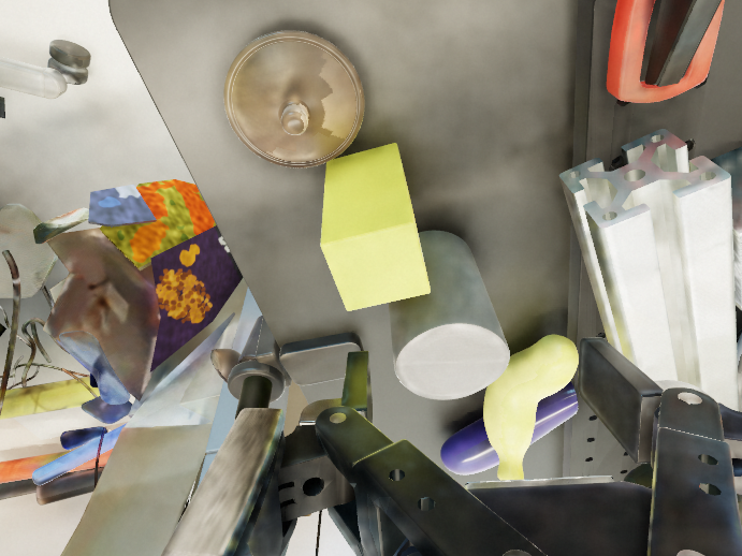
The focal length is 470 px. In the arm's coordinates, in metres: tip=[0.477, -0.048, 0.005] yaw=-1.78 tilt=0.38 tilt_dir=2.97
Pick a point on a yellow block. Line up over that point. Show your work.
Yellow block: pixel (374, 186)
Going straight down, the gripper lands at: (465, 346)
Offset right in the picture ≈ -0.030 m
Offset up in the picture ≈ 0.054 m
Picture right, in the arm's axes = (cos(yaw), sin(yaw)) = (cos(-1.78), sin(-1.78)) = (-0.208, -0.978)
Picture up, in the arm's axes = (-sin(yaw), cos(yaw)) = (0.978, -0.208)
Move = offset right × picture right + offset up × picture up = -0.030 × (-0.208, -0.978) + 0.054 × (0.978, -0.208) = (0.059, 0.018) m
Target = tip + move = (0.477, -0.048) + (0.059, 0.018) = (0.536, -0.030) m
Length of the move = √(0.059² + 0.018²) = 0.062 m
Lined up already (within 0.02 m)? 0.062 ≥ 0.02, so no
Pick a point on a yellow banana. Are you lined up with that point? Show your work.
Yellow banana: pixel (511, 440)
Going straight down, the gripper lands at: (465, 346)
Offset right in the picture ≈ 0.036 m
Offset up in the picture ≈ -0.106 m
Picture right, in the arm's axes = (cos(yaw), sin(yaw)) = (cos(-1.78), sin(-1.78)) = (-0.208, -0.978)
Picture up, in the arm's axes = (-sin(yaw), cos(yaw)) = (0.978, -0.208)
Move = offset right × picture right + offset up × picture up = 0.036 × (-0.208, -0.978) + (-0.106) × (0.978, -0.208) = (-0.111, -0.013) m
Target = tip + move = (0.477, -0.048) + (-0.111, -0.013) = (0.366, -0.061) m
Length of the move = √((-0.111)² + (-0.013)²) = 0.112 m
Lined up (within 0.02 m)? 0.112 ≥ 0.02, so no
